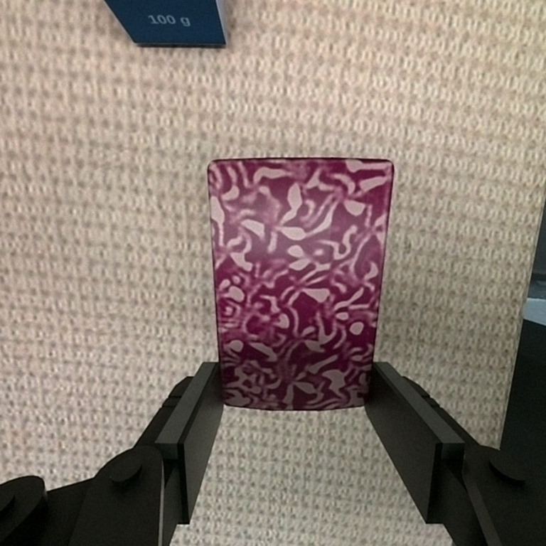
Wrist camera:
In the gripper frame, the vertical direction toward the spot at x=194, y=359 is down.
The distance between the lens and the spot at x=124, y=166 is 13 cm.
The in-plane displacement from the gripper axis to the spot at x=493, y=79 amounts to 11 cm to the right and 14 cm up.
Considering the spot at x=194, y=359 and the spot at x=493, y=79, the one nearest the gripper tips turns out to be the spot at x=194, y=359.
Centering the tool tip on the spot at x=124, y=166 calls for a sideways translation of 9 cm to the left.
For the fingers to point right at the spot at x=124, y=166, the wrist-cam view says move up.
